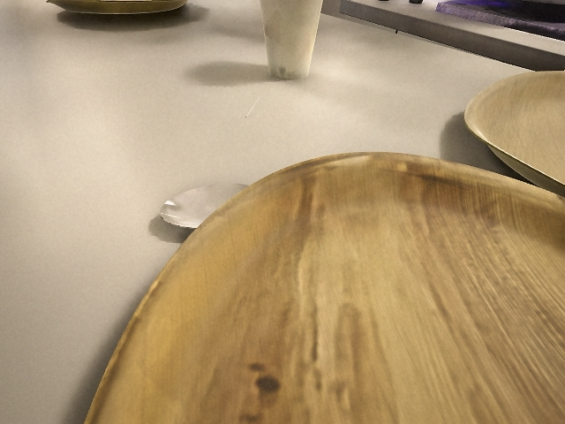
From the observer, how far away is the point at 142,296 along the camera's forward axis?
0.455 ft

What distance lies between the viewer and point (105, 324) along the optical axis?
0.422ft

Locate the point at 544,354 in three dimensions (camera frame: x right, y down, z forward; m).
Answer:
(0.107, 0.058, 0.121)

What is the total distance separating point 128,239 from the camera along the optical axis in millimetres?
163

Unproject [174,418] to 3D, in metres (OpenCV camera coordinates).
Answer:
(-0.036, 0.068, 0.097)

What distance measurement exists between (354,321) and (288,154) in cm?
13.9

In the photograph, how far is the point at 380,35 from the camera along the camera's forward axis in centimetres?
48.2

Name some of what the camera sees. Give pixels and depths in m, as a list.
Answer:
- white cup [285, 62]: 0.319 m

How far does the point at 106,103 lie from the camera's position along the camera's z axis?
282 mm

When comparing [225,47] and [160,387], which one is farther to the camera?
[225,47]

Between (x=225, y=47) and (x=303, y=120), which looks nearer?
(x=303, y=120)

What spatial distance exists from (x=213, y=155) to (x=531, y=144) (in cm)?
25.7

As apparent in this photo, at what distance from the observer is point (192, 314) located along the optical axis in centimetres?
11.7

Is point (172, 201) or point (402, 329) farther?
point (172, 201)

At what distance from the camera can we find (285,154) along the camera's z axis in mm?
227

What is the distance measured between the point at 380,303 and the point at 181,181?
14.5 cm

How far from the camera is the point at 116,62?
36.5 centimetres
